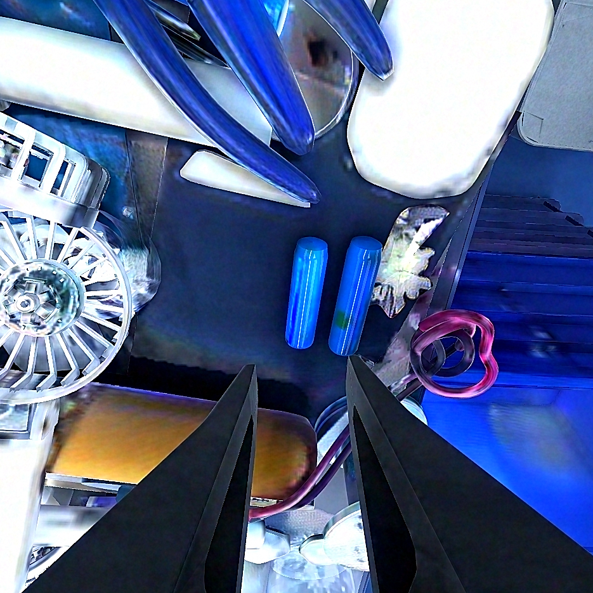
The depth of the white fan near 8,538 is 4.9 inches.
The depth of point 392,89 is 4.7 inches.
The depth of the blue battery near 362,277 is 5.9 inches.
The depth of point 410,252 is 6.2 inches.
The depth of the jagged white scrap near 398,249 is 6.2 inches.
The depth of the blue handled pliers near 134,7 is 3.8 inches.
Relative to the camera, point 453,524 sits at a depth of 2.0 inches.
